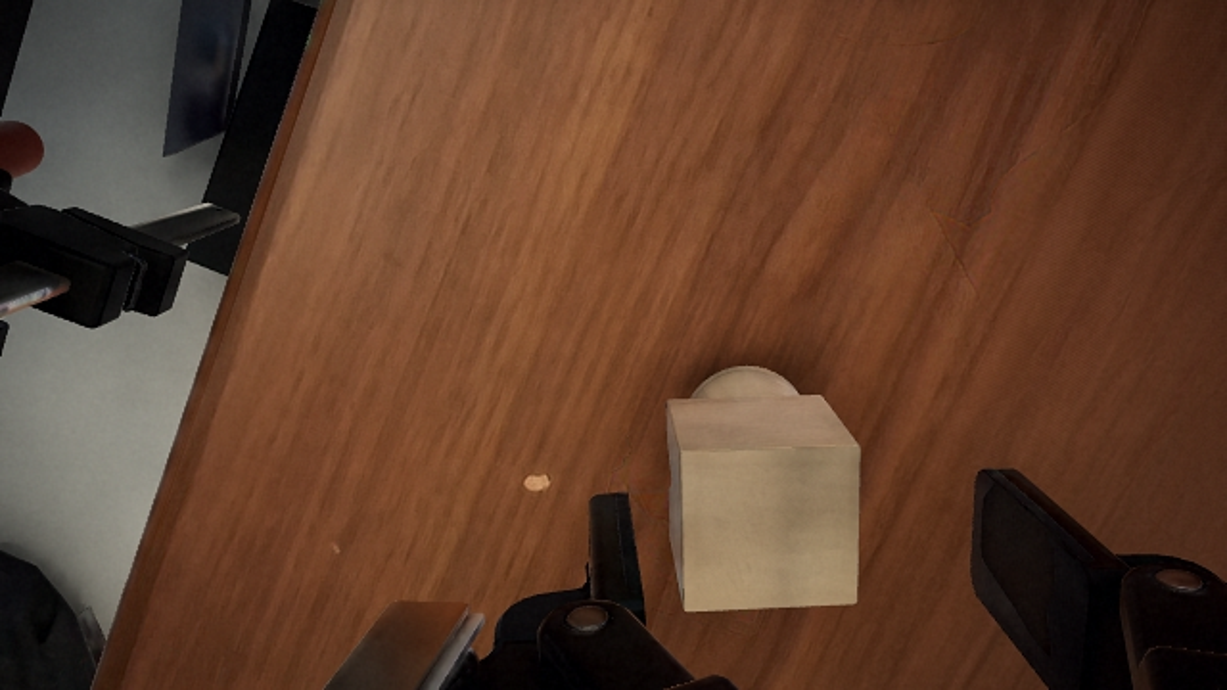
Width-wise, the wooden block at pixel column 781, row 543 comes in at 33 mm.
From where the picture was taken, the wooden block at pixel column 781, row 543 is about 170 mm away.
